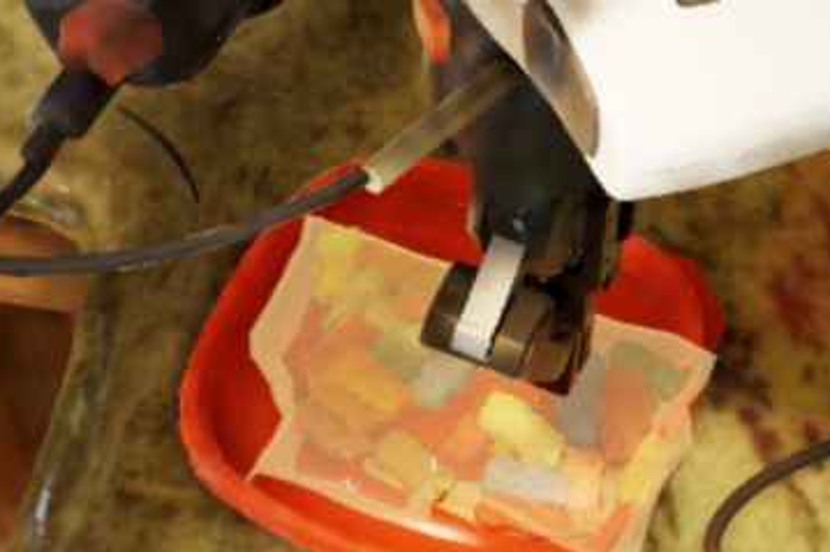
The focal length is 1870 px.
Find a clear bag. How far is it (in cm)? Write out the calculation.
Pixel: (401, 421)
Edge pixels: (249, 341), (679, 460)
Apparent size = √((679 - 249)² + (460 - 341)²) = 446 px
Actual size ≈ 14.3 cm
Distance = focal length · actual size / apparent size = 1870 · 14.3 / 446 = 60.0 cm
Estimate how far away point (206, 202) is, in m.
0.654
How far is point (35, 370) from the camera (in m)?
0.824
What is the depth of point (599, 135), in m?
0.362
